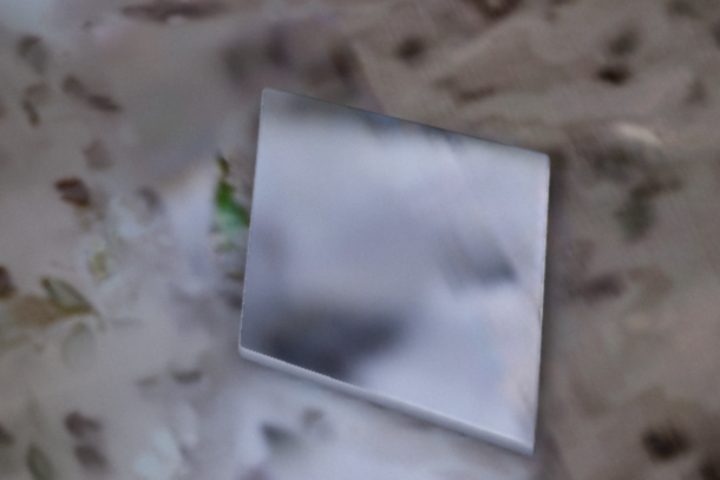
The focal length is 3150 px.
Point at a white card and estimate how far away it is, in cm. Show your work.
Position in the image: (429, 304)
Endpoints: (249, 235), (542, 305)
Apparent size = sqrt((542 - 249)^2 + (305 - 235)^2) = 301 px
Actual size: about 5.0 cm
Distance from the camera = focal length * actual size / apparent size = 3150 * 5.0 / 301 = 52.3 cm
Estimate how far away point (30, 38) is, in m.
0.548
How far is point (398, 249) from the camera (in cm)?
51.7
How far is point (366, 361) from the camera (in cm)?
50.4
